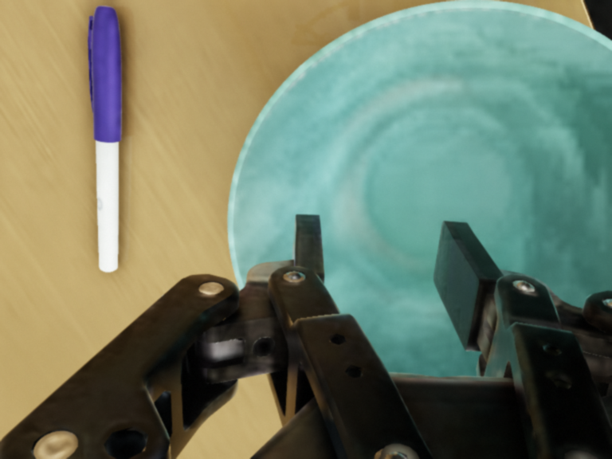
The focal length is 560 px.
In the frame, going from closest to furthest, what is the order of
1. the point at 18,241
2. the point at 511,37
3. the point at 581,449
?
the point at 581,449 < the point at 511,37 < the point at 18,241

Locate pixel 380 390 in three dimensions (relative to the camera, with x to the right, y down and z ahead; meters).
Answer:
(0.012, 0.025, 0.087)

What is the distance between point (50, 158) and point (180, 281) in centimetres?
22.2

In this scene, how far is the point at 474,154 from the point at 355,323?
0.183m

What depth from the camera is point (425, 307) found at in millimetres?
286

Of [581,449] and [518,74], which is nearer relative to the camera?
[581,449]

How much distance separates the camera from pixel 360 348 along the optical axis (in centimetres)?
9.6

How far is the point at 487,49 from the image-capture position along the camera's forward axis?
0.229 m

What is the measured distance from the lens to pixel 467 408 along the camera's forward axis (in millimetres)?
94

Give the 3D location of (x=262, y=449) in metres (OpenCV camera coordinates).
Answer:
(-0.007, 0.034, 0.087)

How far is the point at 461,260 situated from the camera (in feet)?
0.491

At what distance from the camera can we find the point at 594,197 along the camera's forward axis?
0.246 meters

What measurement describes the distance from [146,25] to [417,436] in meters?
0.250

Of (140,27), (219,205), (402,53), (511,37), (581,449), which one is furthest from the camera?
(219,205)

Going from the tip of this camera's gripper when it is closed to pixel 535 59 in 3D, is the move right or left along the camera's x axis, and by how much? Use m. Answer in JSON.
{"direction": "right", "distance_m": 0.069}

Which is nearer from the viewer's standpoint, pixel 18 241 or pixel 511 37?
pixel 511 37

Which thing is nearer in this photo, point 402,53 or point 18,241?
point 402,53

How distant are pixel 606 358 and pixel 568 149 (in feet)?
0.479

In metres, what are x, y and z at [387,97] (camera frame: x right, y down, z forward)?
(0.037, -0.060, 0.256)

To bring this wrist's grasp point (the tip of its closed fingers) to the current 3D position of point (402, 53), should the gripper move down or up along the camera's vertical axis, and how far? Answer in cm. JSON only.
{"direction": "up", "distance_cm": 7.8}

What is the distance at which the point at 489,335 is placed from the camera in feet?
0.448

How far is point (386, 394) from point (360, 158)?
19.5 centimetres

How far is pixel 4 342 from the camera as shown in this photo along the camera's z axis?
358 mm

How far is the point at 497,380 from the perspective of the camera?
103 mm

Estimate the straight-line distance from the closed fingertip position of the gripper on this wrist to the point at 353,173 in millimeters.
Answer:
106

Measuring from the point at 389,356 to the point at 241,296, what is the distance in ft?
0.518

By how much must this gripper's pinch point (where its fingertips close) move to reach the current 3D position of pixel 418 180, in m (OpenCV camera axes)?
(0.032, -0.029, 0.098)
